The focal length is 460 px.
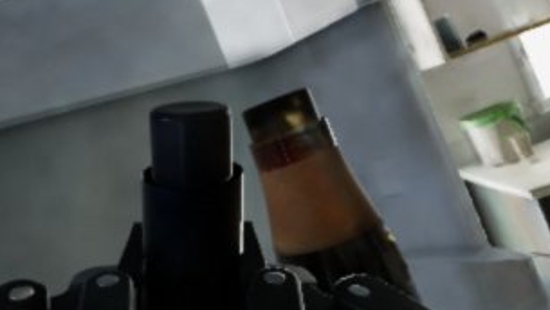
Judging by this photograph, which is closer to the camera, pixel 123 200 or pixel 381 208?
pixel 123 200

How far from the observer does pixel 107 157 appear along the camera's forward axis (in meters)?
0.304

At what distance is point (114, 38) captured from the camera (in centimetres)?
17.8

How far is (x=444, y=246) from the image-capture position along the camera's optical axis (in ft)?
1.236

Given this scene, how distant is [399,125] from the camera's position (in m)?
0.367

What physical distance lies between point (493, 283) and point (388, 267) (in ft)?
0.529

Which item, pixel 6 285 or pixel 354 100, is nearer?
pixel 6 285

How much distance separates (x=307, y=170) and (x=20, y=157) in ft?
0.588

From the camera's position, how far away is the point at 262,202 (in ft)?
1.291

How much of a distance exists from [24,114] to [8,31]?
0.138 m

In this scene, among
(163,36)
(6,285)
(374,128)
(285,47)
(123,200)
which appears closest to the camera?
(6,285)

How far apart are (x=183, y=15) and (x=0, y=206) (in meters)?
0.166

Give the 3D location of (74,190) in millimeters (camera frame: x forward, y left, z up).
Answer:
(285, 130, -23)

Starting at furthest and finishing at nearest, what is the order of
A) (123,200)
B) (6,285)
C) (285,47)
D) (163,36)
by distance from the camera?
(285,47), (123,200), (163,36), (6,285)

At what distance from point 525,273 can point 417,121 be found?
11.5cm

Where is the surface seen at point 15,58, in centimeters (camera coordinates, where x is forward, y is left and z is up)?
(15.2, 9.4, 3.5)

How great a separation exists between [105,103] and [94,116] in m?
0.013

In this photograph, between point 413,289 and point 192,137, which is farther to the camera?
point 413,289

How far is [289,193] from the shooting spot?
21.0 centimetres

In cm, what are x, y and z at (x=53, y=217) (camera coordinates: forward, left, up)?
(27.2, 13.8, -3.9)

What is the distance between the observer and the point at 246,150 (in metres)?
0.393

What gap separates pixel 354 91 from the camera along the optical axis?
14.96 inches

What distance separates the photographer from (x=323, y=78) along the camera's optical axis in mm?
393
